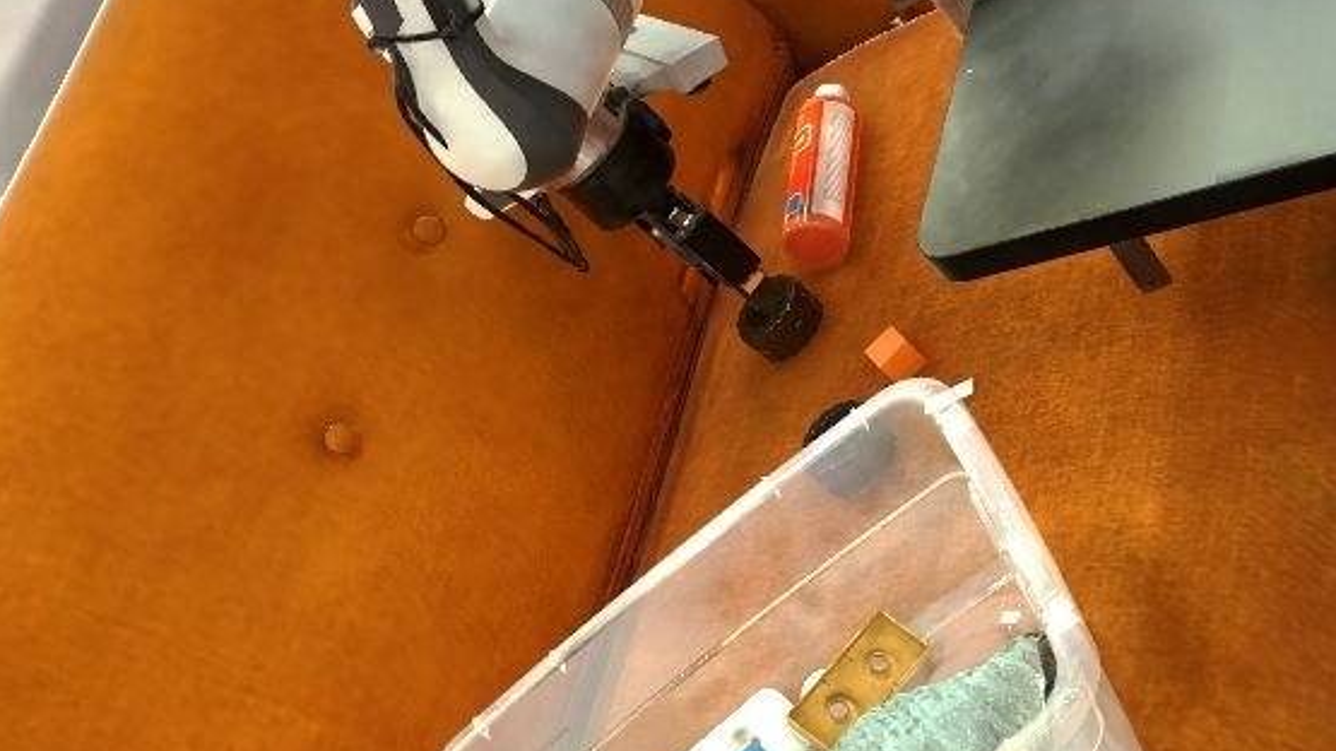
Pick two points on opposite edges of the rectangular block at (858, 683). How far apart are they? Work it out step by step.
Actual size: about 9.0 cm
Edges: (809, 741), (907, 628)
Apparent size = sqrt((907 - 809)^2 + (741 - 628)^2) = 150 px
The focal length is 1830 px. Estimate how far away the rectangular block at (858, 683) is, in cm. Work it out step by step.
Depth = focal length * actual size / apparent size = 1830 * 9.0 / 150 = 109.8 cm
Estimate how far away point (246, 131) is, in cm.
128.5
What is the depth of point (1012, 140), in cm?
78.3
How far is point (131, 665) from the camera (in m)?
1.121
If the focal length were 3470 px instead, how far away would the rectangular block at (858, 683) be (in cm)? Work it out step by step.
Depth = focal length * actual size / apparent size = 3470 * 9.0 / 150 = 208.2 cm
